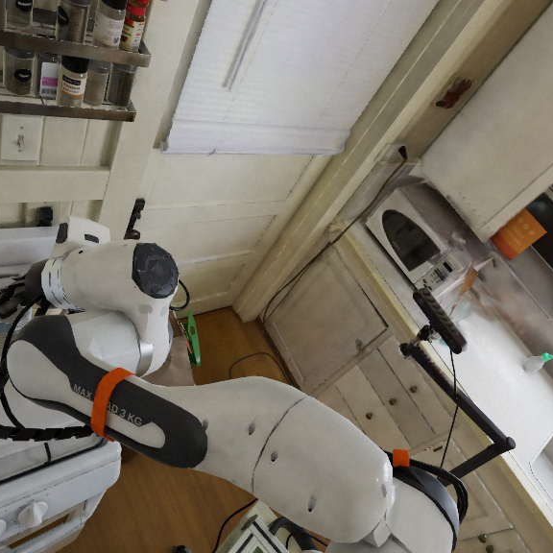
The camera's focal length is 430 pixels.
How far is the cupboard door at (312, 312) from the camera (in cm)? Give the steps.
Real size ~ 48.6 cm
Endpoints: (291, 288), (350, 357)
Apparent size = sqrt((350 - 291)**2 + (357 - 288)**2) = 91 px
Depth = focal length * real size / apparent size = 430 * 48.6 / 91 = 229.6 cm
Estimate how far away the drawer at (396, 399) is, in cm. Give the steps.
Real size ~ 43.1 cm
Endpoints: (367, 356), (424, 441)
Apparent size = sqrt((424 - 367)**2 + (441 - 356)**2) = 102 px
Depth = focal length * real size / apparent size = 430 * 43.1 / 102 = 181.7 cm
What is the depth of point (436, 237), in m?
1.786
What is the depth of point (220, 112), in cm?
123.6
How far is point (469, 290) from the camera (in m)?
2.155
